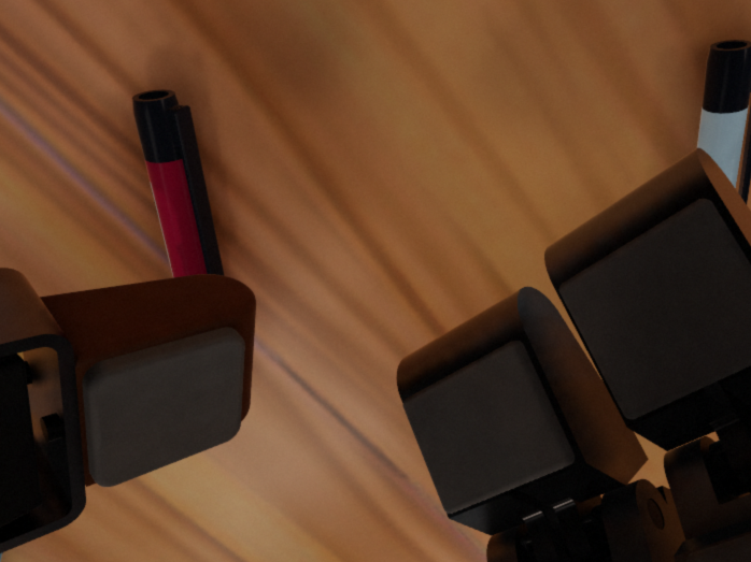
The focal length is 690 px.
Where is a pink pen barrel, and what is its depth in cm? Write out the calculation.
Pixel: (154, 128)
Edge pixels: (151, 191), (204, 178)
Size in the image = √((204 - 151)² + (191 - 178)²) = 55 px
Real size ≈ 1.2 cm
Distance from the camera = focal length · real size / size in the image = 690 · 1.2 / 55 = 15.1 cm
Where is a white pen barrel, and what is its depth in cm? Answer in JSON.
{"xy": [724, 102], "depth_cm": 14.5}
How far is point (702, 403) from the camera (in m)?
0.099
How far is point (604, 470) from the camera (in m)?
0.107
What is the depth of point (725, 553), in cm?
8.9
